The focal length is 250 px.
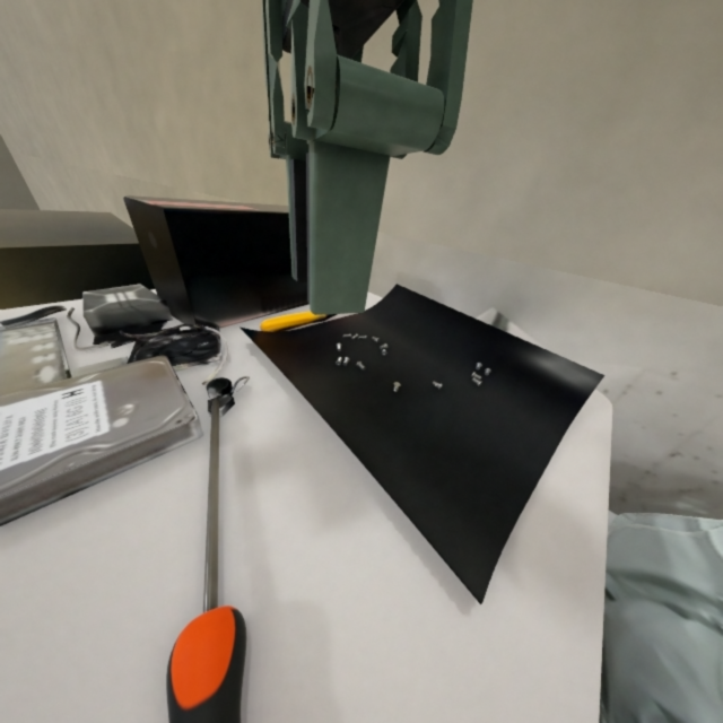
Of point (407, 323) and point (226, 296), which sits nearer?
point (226, 296)

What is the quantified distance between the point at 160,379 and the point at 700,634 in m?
0.538

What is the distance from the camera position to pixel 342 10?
0.068 m

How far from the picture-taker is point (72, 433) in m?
0.162

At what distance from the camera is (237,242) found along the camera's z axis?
29.6cm

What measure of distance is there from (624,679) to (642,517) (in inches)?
10.13

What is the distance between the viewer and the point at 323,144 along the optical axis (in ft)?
0.219

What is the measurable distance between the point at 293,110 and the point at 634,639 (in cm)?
47.7

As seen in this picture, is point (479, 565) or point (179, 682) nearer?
point (179, 682)

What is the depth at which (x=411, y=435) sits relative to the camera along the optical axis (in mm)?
217

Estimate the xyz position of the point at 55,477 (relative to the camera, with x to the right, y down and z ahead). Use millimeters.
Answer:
(-172, 65, 140)

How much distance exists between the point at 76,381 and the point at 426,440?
28.9 cm

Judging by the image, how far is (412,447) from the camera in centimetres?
20.4

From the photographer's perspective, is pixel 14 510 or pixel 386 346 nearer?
pixel 14 510

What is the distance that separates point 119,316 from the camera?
0.947ft

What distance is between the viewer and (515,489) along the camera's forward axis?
187mm

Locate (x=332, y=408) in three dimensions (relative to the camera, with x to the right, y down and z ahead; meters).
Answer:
(-0.025, 0.040, 0.215)
